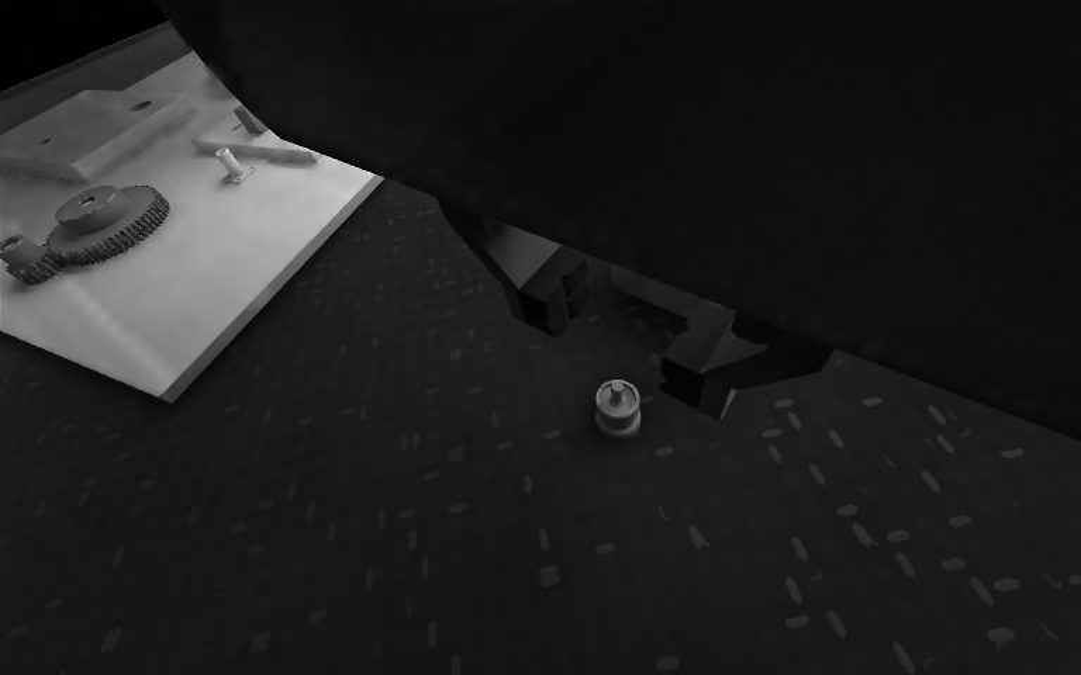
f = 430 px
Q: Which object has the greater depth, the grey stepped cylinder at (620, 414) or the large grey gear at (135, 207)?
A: The large grey gear.
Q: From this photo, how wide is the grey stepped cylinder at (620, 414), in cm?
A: 1.3 cm.
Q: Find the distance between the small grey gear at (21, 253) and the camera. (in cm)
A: 23.3 cm.
